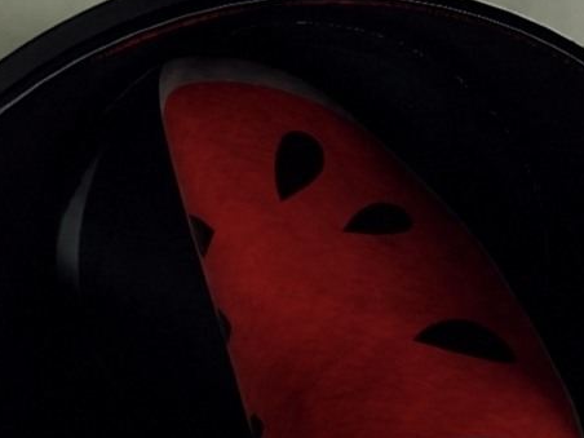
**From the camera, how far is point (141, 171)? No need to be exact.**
7 in.

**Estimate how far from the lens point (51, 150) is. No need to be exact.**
6 in.

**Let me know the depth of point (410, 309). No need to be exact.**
5 in.

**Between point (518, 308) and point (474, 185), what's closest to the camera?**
Point (518, 308).

